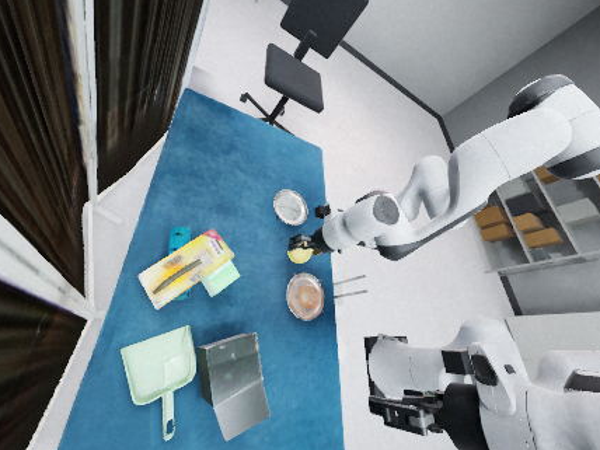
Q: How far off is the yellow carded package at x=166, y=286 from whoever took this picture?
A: The depth at the yellow carded package at x=166, y=286 is 20.1 inches.
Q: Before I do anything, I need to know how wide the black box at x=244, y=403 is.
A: A grasp on the black box at x=244, y=403 requires a jaw opening of about 4.7 inches.
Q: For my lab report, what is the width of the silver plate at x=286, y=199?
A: From the image, the width of the silver plate at x=286, y=199 is estimated at 5.4 inches.
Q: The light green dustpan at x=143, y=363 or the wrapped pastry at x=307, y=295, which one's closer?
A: In the depth comparison of the wrapped pastry at x=307, y=295 and the light green dustpan at x=143, y=363, the closer one is the light green dustpan.
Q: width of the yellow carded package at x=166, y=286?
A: The width of the yellow carded package at x=166, y=286 is 3.5 inches.
